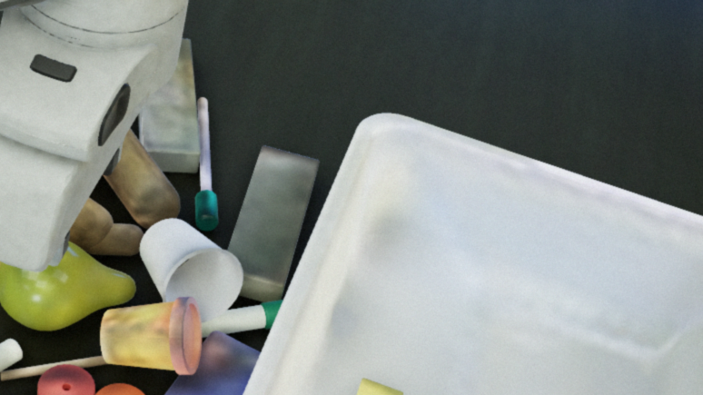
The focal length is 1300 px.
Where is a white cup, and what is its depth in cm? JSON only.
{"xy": [193, 261], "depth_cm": 89.0}
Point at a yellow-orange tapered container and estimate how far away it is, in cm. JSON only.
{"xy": [164, 336], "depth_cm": 79.3}
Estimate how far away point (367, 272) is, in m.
0.92
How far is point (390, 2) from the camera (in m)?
1.14
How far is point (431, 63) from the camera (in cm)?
109.2
